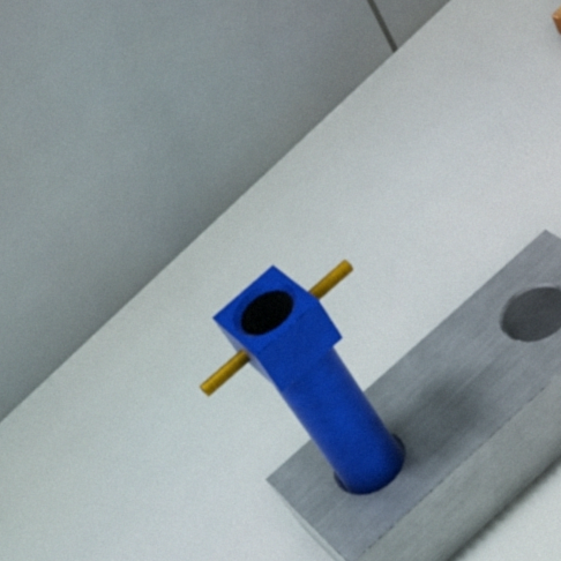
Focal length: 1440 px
How far off is the blue tube holder at (291,351) from whoever took this picture? Use a full sentence.
The distance from the camera to the blue tube holder at (291,351) is 18.7 inches.
What distance is the surface at (43,403) from the camera at? Use a full sentence.
The surface at (43,403) appears at a camera distance of 27.7 inches.
Please compare the surface at (539,126) and the surface at (479,364) and say which is nearer to the camera. Use a full sentence.
Of the surface at (539,126) and the surface at (479,364), the shallower in depth is the surface at (479,364).
Could you estimate how far the block at (444,404) is from the camera? Use a full sentence.
Seen from the camera, the block at (444,404) lies at a depth of 21.3 inches.
What's the camera depth reading for the surface at (99,43)? Use a full sentence.
The distance between the lens and the surface at (99,43) is 26.4 inches.
Depth estimate for the surface at (222,182), please. Use a full sentence.
Along the camera's viewing axis, the surface at (222,182) is 29.1 inches out.
